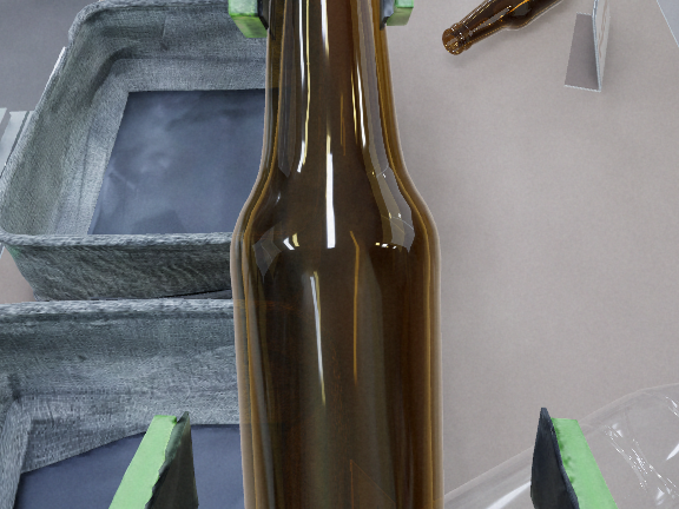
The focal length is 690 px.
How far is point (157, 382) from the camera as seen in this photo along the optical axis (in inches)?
17.79

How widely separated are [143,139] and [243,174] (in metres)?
0.105

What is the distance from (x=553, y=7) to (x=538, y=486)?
67.9 centimetres

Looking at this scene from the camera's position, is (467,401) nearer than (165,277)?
Yes

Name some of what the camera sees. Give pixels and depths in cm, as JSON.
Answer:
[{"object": "sign", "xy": [585, 74], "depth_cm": 65.1}]

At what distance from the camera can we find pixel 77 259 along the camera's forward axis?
18.32 inches

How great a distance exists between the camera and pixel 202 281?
49.6 centimetres

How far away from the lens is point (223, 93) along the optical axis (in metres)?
0.652

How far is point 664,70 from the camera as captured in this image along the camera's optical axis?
0.653m

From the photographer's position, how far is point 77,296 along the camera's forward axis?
1.655ft

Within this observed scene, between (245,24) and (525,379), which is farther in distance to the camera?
(525,379)

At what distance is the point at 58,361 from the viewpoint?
0.434 m

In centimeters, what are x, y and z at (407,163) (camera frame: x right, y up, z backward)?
(5.8, 7.9, -59.3)

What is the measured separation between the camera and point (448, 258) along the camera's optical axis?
52.9 cm

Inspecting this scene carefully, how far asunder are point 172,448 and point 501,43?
0.637 metres

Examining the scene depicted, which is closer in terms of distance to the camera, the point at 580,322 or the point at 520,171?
the point at 580,322

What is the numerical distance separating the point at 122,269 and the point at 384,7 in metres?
0.362

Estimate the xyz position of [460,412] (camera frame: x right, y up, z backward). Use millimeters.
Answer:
(80, -104, -452)
